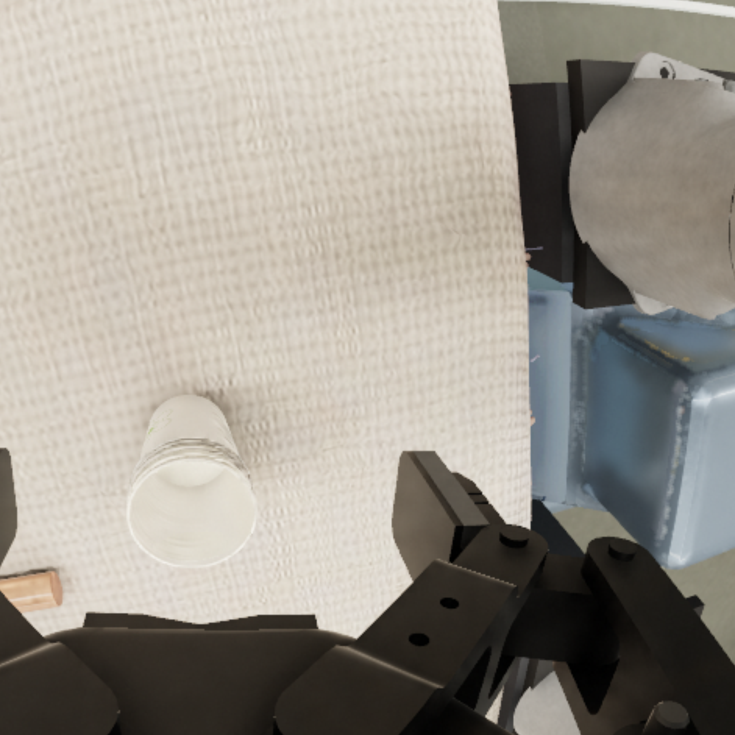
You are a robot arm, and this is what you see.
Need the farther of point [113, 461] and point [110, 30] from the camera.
point [113, 461]
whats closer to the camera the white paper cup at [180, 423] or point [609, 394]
the white paper cup at [180, 423]
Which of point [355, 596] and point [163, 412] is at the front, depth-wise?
point [163, 412]
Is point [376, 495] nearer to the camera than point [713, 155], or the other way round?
point [713, 155]
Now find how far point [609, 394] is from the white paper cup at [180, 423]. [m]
0.435 meters
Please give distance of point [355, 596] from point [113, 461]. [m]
0.224 meters
